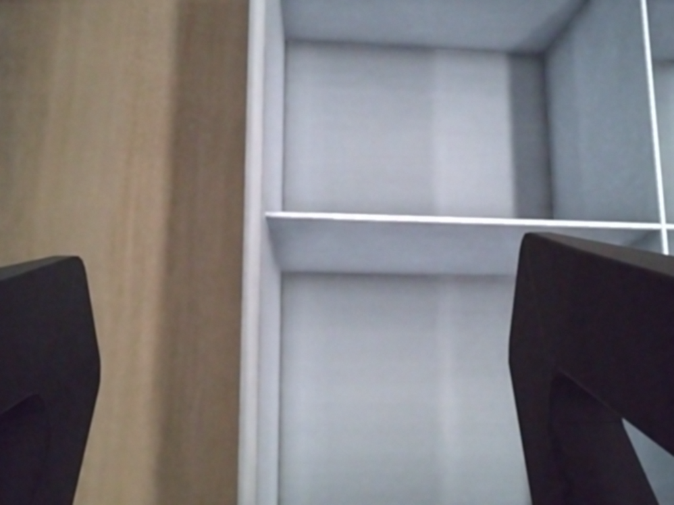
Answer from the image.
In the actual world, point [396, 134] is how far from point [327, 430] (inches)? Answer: Approx. 3.0 inches.
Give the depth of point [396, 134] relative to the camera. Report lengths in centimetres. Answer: Approx. 20.7 centimetres.
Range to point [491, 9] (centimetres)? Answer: Approx. 19.4 centimetres.
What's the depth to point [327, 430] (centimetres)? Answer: Approx. 18.9 centimetres.
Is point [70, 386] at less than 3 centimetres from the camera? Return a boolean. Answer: False
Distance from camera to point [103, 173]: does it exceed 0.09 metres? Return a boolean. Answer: True
